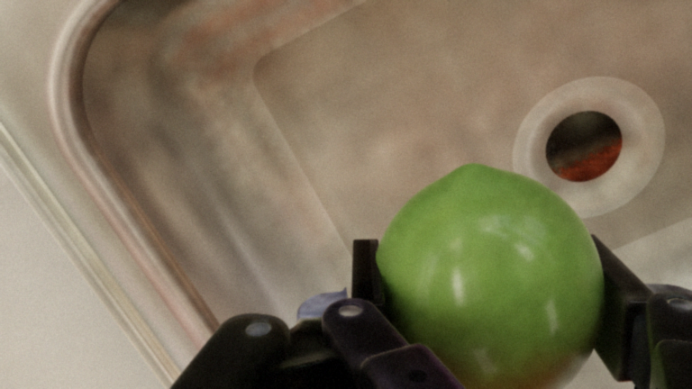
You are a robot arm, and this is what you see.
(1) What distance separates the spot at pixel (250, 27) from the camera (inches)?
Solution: ~13.0 inches
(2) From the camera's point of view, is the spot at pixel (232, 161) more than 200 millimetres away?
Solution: Yes
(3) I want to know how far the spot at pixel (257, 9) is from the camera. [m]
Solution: ~0.324 metres
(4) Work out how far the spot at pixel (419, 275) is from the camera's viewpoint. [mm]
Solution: ~131 millimetres
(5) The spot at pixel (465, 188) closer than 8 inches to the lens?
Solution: Yes
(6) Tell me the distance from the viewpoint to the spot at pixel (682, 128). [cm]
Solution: ~35.3 centimetres
